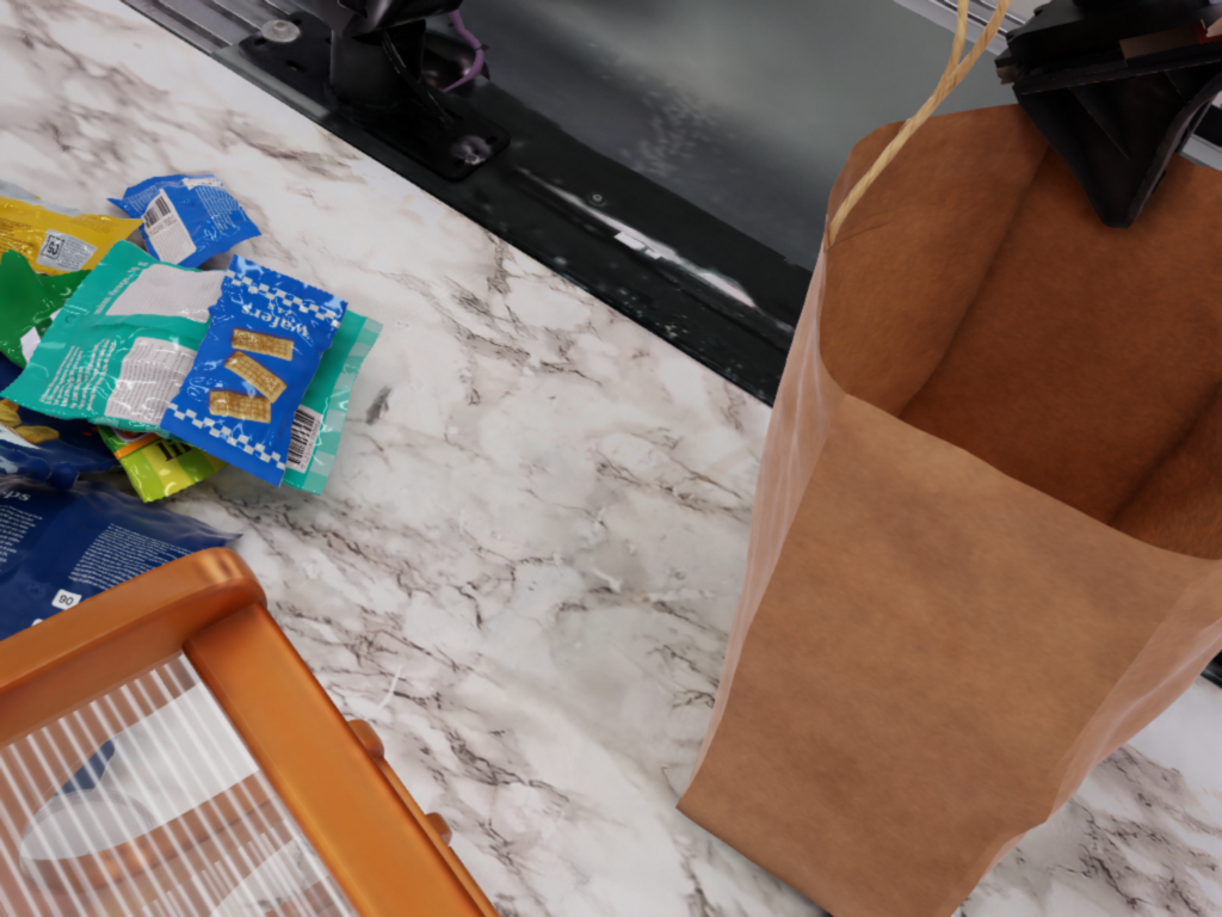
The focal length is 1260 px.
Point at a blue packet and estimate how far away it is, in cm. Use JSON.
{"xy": [246, 398], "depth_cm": 63.8}
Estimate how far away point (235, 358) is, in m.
0.64
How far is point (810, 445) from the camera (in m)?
0.41
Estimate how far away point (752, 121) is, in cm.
97.8
